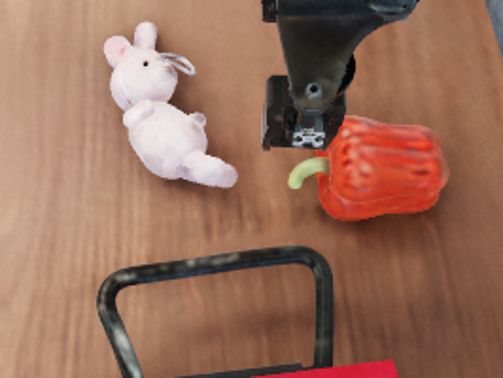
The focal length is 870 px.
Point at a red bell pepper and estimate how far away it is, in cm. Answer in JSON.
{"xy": [392, 167], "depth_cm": 41.0}
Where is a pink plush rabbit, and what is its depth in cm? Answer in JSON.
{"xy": [156, 138], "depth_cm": 42.5}
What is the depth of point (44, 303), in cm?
40.7
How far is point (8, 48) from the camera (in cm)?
48.0
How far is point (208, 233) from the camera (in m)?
0.431
